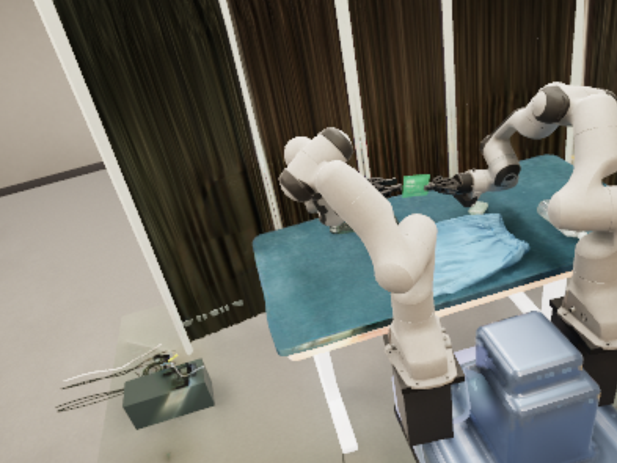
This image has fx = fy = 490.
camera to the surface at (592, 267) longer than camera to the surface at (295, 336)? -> Nope.
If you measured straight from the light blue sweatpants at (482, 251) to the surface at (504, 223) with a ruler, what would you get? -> Around 0.21 meters, point to point.
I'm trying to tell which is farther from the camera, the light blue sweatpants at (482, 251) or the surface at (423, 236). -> Farther: the light blue sweatpants at (482, 251)
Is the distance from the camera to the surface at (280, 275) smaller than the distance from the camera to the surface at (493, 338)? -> Nope.
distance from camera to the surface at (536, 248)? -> 1.71 meters or so.
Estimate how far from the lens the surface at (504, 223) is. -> I'd say 1.86 meters.
